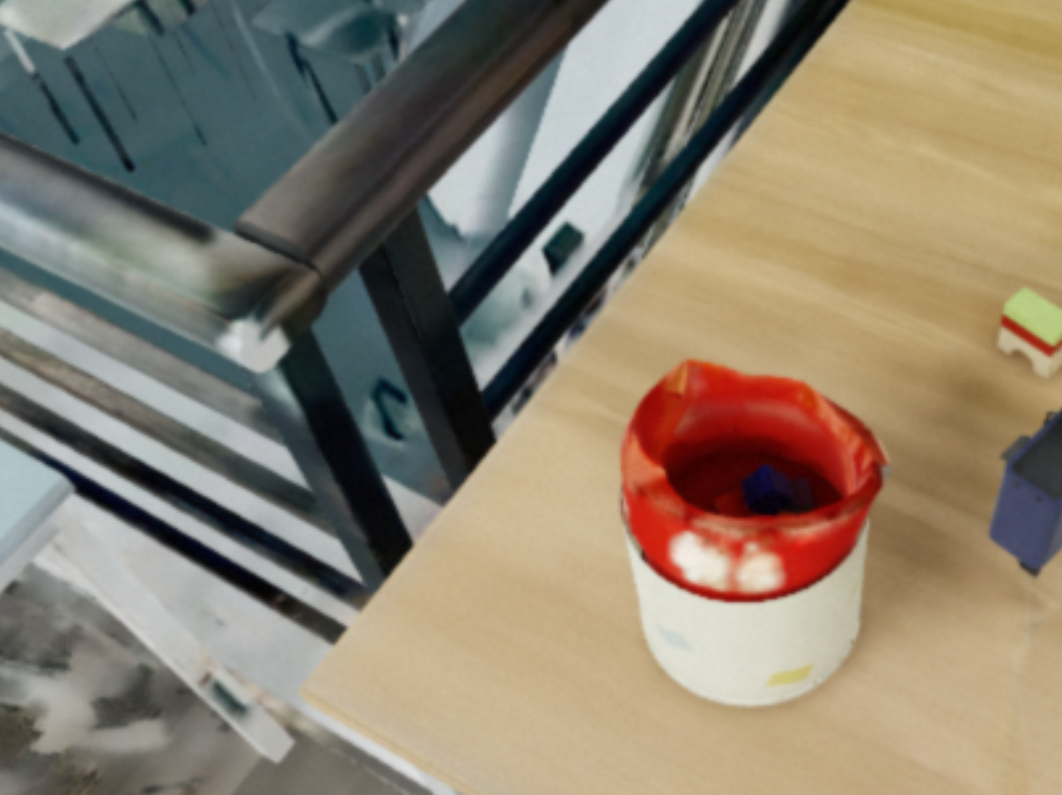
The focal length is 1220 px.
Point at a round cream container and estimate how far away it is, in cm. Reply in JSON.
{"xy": [722, 592], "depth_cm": 87.3}
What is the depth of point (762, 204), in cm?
132.5
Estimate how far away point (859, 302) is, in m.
1.242
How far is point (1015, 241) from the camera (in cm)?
127.2
